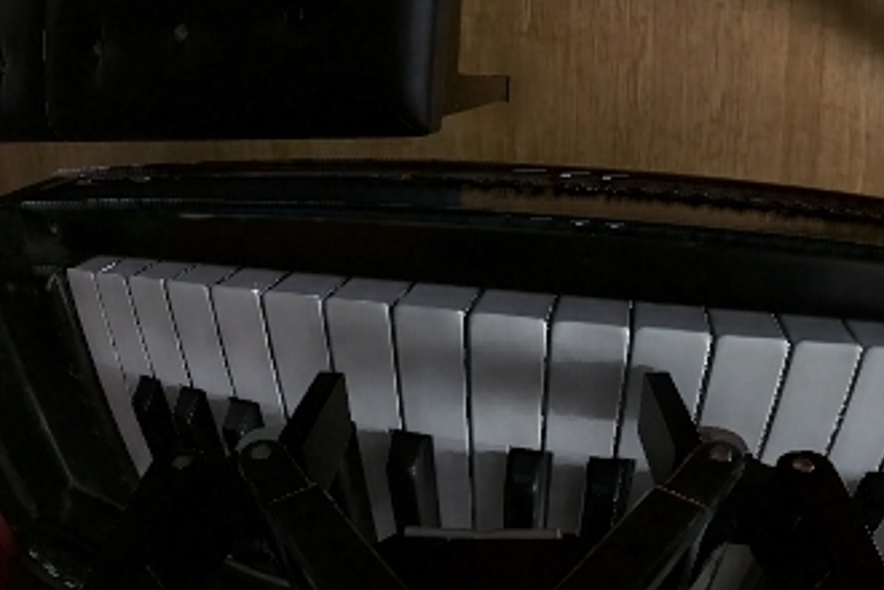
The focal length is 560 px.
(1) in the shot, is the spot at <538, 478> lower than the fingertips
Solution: yep
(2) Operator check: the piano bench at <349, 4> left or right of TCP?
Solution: left
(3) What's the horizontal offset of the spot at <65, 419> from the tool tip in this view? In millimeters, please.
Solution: left 233
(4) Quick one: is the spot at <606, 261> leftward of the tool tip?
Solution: nope
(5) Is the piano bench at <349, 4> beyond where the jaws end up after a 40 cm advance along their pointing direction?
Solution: nope
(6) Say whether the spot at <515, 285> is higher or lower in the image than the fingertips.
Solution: higher
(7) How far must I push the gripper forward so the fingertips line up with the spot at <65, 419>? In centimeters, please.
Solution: 4.1
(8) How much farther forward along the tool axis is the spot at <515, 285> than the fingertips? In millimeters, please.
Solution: 15
